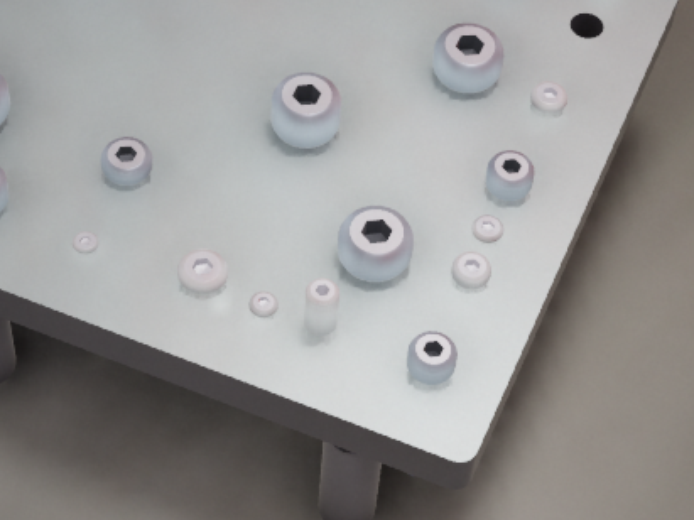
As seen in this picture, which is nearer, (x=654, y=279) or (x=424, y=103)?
(x=424, y=103)

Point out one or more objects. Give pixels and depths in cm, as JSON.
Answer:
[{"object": "silver screw", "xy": [298, 95], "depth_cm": 33.6}]

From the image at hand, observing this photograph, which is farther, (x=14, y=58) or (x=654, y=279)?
(x=654, y=279)

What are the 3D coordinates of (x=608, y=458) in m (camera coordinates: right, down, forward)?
(0.047, 0.036, 0.350)

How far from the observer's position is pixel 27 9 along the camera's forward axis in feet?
1.154

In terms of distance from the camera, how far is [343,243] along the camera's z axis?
31.8 centimetres

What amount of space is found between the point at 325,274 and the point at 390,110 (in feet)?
0.121

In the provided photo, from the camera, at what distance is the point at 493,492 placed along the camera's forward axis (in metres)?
0.345

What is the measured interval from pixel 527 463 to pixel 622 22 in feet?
0.270

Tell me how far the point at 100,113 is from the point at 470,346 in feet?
0.255

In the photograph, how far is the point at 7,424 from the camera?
0.348 meters

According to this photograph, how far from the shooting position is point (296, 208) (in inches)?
12.97

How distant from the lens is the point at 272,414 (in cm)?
31.4

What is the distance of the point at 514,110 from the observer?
1.129ft

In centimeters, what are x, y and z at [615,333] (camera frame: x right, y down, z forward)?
(5.0, 1.4, 36.5)

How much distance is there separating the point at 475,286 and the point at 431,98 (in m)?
0.041

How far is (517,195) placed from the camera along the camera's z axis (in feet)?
1.084
